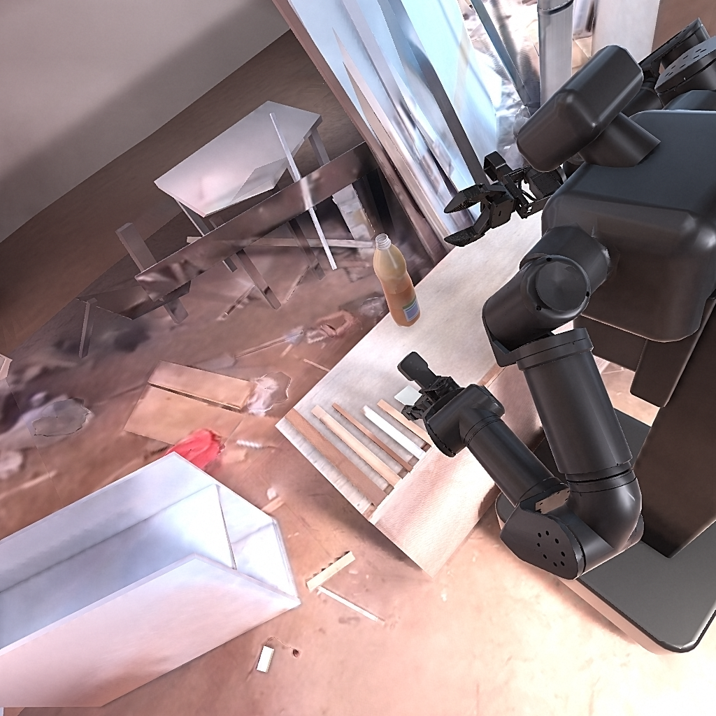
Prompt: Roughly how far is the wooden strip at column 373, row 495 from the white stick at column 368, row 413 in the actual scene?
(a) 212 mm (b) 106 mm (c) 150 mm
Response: a

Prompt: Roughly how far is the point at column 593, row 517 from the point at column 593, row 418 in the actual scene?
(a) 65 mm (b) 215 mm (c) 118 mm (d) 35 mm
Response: c

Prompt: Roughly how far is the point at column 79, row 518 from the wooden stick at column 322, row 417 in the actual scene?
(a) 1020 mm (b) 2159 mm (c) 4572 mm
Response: a

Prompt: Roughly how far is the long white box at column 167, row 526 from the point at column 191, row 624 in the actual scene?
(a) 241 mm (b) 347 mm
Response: b

